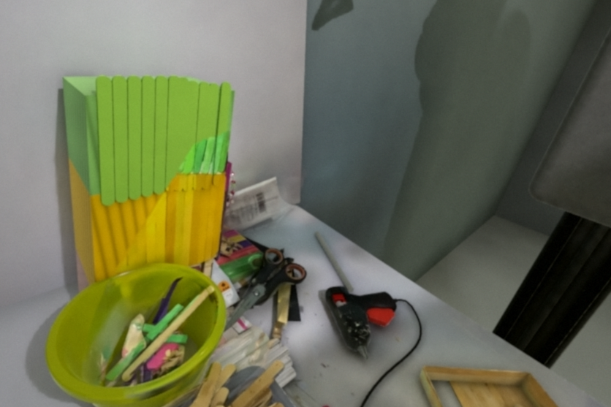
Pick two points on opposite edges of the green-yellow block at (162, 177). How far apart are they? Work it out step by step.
Real size ≈ 15.3 cm
Edges: (71, 184), (230, 172)
Size in pixels = √((230 − 71)² + (184 − 172)²) = 159 px
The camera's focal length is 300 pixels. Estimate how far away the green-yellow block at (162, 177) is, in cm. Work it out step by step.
Distance = focal length × real size ÷ size in pixels = 300 × 15.3 ÷ 159 = 28.9 cm
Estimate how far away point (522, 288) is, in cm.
60.0
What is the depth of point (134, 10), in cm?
31.7
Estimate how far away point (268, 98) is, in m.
0.477
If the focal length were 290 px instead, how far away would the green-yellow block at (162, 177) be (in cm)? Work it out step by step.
Distance = focal length × real size ÷ size in pixels = 290 × 15.3 ÷ 159 = 27.9 cm
